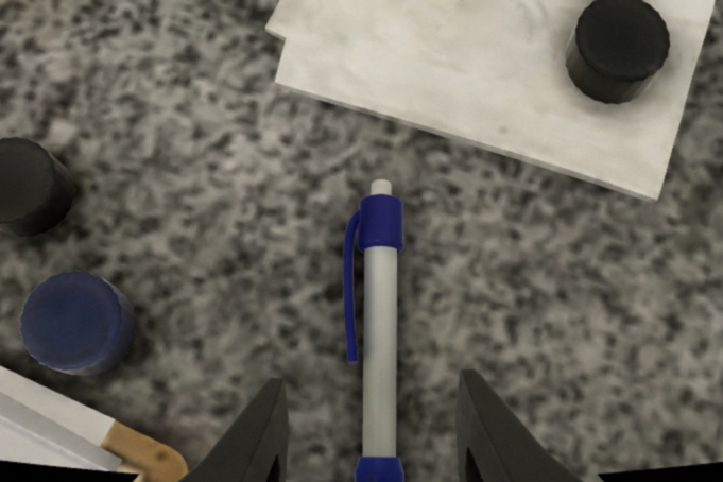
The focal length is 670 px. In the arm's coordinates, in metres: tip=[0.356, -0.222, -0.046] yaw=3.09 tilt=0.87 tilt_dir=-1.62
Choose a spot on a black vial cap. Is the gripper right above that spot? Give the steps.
Black vial cap: at (622, 52)
Where the gripper would land: (370, 408)
Gap right in the picture ≈ 0.068 m
Gap up in the picture ≈ 0.096 m
Picture right, in the arm's axes = (cos(yaw), sin(yaw)) = (cos(3.09), sin(3.09)) = (-0.999, 0.052)
Picture up, in the arm's axes = (-sin(yaw), cos(yaw)) = (-0.052, -0.999)
Move = gap right × picture right + gap up × picture up = 0.068 × (-0.999, 0.052) + 0.096 × (-0.052, -0.999) = (-0.073, -0.092) m
Goal = tip + move = (0.356, -0.222) + (-0.073, -0.092) = (0.283, -0.314) m
Distance to move = √((-0.073)² + (-0.092)²) = 0.117 m
Lined up (within 0.02 m)? 0.117 ≥ 0.02, so no
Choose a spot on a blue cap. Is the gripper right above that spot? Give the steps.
Blue cap: at (79, 341)
Where the gripper would land: (370, 408)
Gap right in the picture ≈ -0.073 m
Gap up in the picture ≈ 0.016 m
Picture right, in the arm's axes = (cos(yaw), sin(yaw)) = (cos(3.09), sin(3.09)) = (-0.999, 0.052)
Picture up, in the arm's axes = (-sin(yaw), cos(yaw)) = (-0.052, -0.999)
Move = gap right × picture right + gap up × picture up = -0.073 × (-0.999, 0.052) + 0.016 × (-0.052, -0.999) = (0.072, -0.020) m
Goal = tip + move = (0.356, -0.222) + (0.072, -0.020) = (0.428, -0.242) m
Distance to move = √(0.072² + (-0.020)²) = 0.075 m
Lined up (within 0.02 m)? 0.075 ≥ 0.02, so no
